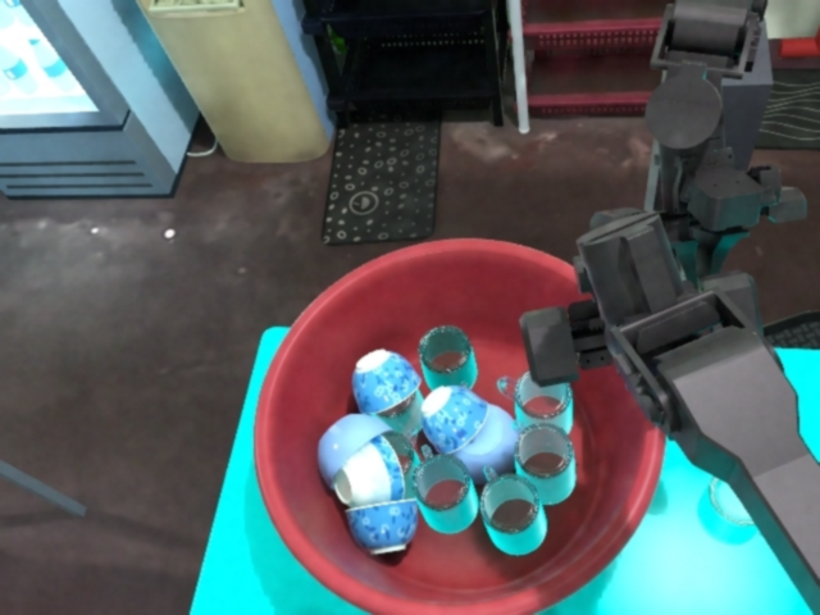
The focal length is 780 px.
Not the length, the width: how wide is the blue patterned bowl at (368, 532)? About 70 mm.
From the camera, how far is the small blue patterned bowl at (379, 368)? About 877 mm.
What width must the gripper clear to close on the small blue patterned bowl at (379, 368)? About 73 mm.
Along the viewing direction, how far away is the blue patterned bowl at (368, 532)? About 821 mm.
